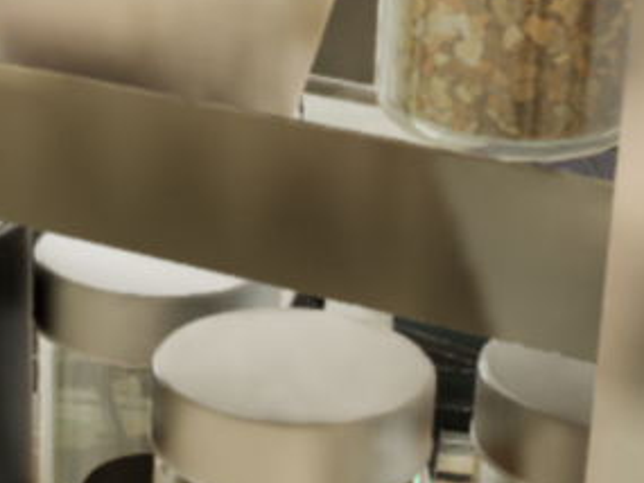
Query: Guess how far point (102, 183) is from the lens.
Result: It's about 29.2 centimetres away.
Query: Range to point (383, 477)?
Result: Looks like 31.2 centimetres.
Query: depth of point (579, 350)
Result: That's 26.9 centimetres.
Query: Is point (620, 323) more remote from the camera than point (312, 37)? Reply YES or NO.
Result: NO
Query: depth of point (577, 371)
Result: About 32.7 centimetres from the camera.
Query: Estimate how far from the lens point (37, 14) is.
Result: I'd say 29.7 centimetres.
